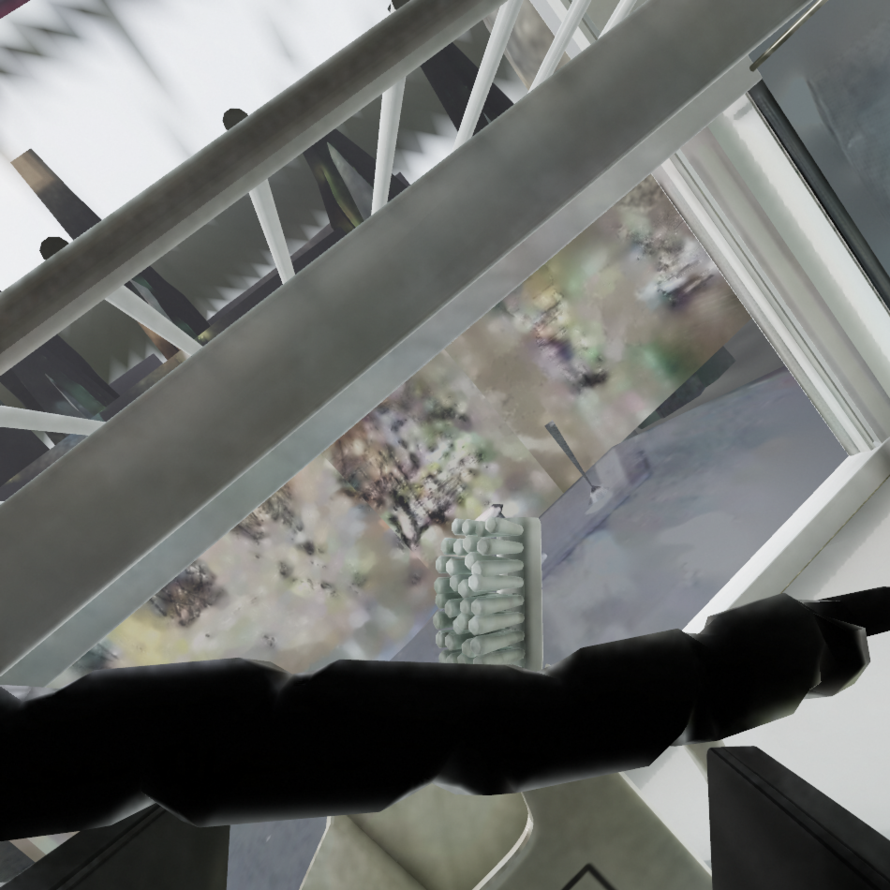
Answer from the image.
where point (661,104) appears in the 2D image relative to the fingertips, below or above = Above
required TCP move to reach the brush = Right: 0cm; up: 2cm; forward: 10cm
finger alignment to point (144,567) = Left: 16cm; up: 3cm
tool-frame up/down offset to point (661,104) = Up: 15cm
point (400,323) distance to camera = 12cm
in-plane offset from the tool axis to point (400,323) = Left: 2cm; up: 9cm
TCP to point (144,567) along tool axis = 17cm
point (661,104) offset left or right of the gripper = Right: 4cm
